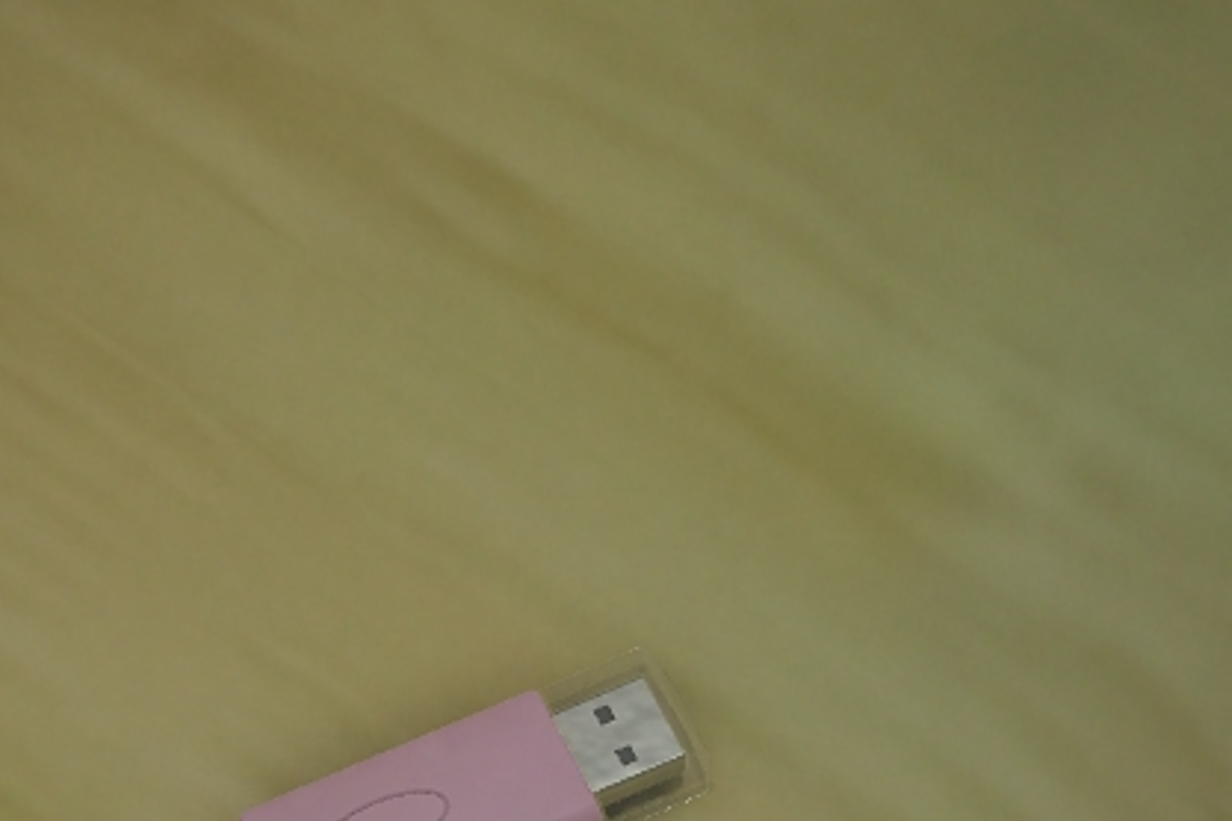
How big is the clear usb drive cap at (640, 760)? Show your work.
Actual size ≈ 1.9 cm
Opposite edges: (597, 665), (664, 812)
Size in the image = √((664 − 597)² + (812 − 665)²) = 162 px
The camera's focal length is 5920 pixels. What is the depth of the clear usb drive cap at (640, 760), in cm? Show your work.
Distance = focal length × actual size ÷ size in the image = 5920 × 1.9 ÷ 162 = 69.4 cm
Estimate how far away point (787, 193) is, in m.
0.749
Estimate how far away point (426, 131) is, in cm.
75.4
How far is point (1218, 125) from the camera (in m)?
0.753
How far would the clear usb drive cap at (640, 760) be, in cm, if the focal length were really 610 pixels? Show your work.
Distance = focal length × actual size ÷ size in the image = 610 × 1.9 ÷ 162 = 7.2 cm
